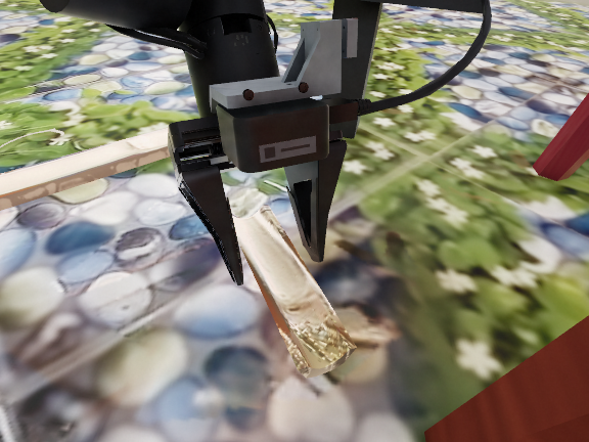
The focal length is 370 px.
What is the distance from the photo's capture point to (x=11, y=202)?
0.293 metres

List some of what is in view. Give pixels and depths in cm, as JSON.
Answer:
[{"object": "short pale bamboo offcut", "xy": [277, 272], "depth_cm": 25.3}]

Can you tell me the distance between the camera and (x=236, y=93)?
0.149 m

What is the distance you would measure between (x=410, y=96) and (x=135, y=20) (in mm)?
145

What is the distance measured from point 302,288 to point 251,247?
0.162 feet

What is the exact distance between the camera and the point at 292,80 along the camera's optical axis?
16.8cm

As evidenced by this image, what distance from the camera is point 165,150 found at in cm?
36.3

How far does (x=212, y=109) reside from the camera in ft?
0.656

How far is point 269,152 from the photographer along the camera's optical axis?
14.9 centimetres

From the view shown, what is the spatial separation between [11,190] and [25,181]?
0.014 m

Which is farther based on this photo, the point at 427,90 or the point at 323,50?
the point at 427,90

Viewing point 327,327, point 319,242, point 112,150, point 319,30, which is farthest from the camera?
point 112,150

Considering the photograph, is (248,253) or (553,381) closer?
(553,381)

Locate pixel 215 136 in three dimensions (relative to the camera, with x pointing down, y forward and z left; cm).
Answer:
(-4.8, 20.8, 4.5)

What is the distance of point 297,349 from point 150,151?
250 millimetres

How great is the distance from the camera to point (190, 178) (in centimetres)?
19.6

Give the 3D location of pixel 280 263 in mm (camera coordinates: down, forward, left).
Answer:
(30, 257, 10)

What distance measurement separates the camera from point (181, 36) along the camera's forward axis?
0.200 metres
